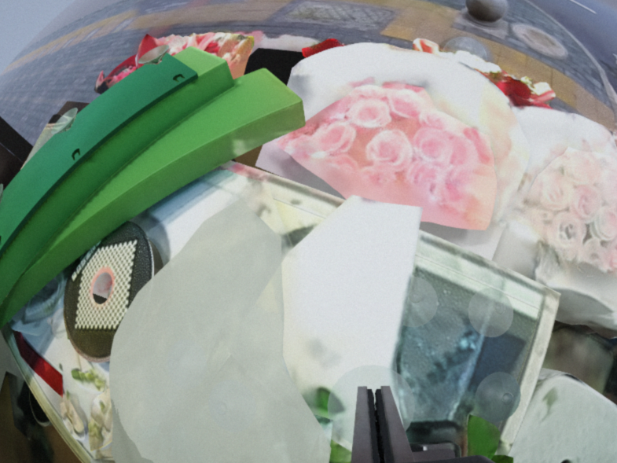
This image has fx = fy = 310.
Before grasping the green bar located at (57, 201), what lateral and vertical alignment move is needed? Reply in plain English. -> 315 mm to the left and 122 mm up in the tool frame.
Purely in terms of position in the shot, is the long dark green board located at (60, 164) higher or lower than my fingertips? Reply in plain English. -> The long dark green board located at (60, 164) is higher in the shot.
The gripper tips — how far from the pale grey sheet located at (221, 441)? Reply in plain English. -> About 113 mm from the pale grey sheet located at (221, 441).
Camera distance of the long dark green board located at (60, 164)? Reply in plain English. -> Roughly 200 mm.
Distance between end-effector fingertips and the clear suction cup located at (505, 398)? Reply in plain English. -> 135 mm, roughly.
